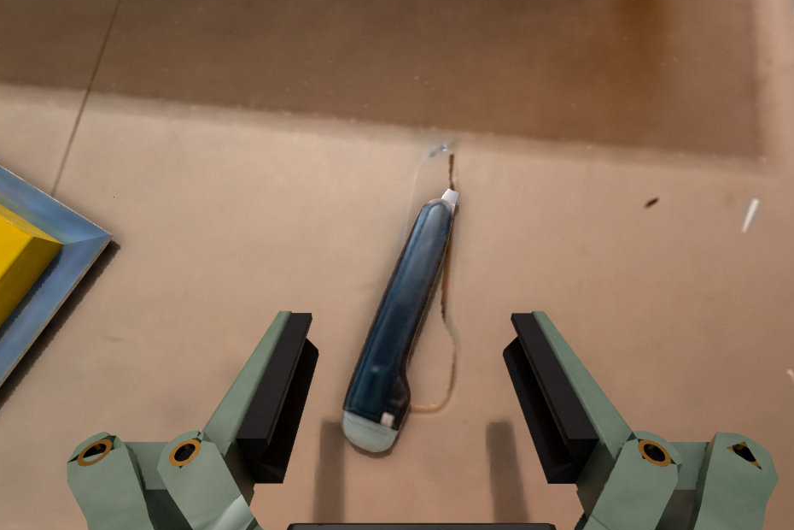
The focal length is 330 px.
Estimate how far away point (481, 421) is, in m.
0.183
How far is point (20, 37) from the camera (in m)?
0.223
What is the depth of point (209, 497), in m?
0.066
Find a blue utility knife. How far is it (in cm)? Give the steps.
Location: (389, 339)
Endpoints: (361, 447), (446, 190)
Size in the image = sqrt((446 - 361)**2 + (447 - 190)**2) = 271 px
Actual size ~ 14.8 cm
Depth = focal length * actual size / size in the image = 330 * 14.8 / 271 = 18.0 cm
